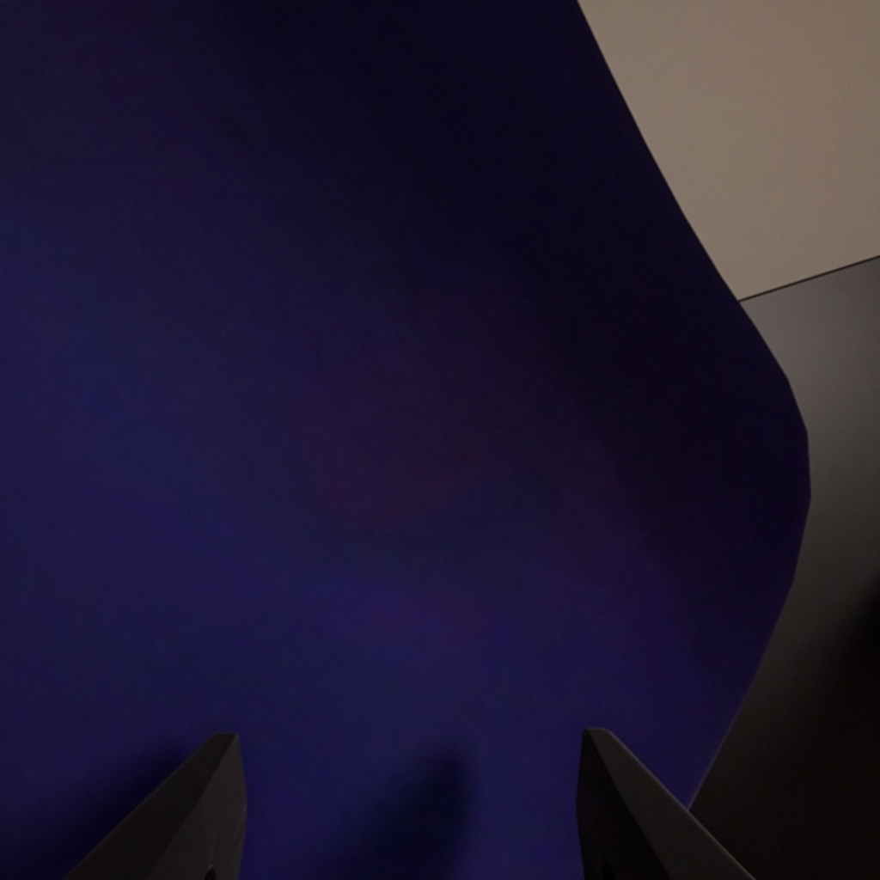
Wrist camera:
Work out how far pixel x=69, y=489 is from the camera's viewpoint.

12.3 centimeters or so.

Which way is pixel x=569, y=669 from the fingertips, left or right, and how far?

I'd say 2.6 centimeters right.

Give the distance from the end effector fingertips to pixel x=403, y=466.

approx 4.6 centimeters

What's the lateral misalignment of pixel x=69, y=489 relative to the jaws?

About 5.2 centimeters left.

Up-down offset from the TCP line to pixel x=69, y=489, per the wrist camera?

Move 2.2 centimeters up.

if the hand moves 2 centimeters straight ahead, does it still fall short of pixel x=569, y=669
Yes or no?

yes

